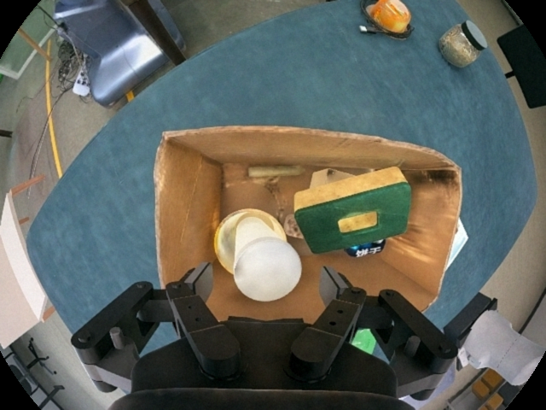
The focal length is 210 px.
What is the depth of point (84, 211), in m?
0.28
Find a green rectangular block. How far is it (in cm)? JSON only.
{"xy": [381, 198], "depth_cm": 16.8}
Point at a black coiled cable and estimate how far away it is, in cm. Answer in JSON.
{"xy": [404, 33], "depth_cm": 24.8}
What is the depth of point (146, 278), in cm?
29.0
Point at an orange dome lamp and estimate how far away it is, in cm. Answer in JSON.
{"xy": [397, 15], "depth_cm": 21.5}
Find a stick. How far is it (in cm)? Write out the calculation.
Pixel: (268, 170)
Opposite edges: (248, 172), (305, 169)
Size in the image = sqrt((305 - 248)**2 + (172 - 169)**2) = 57 px
True size ~ 7.2 cm
Distance = focal length * true size / size in the image = 210 * 7.2 / 57 = 26.5 cm
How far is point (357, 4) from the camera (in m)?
0.26
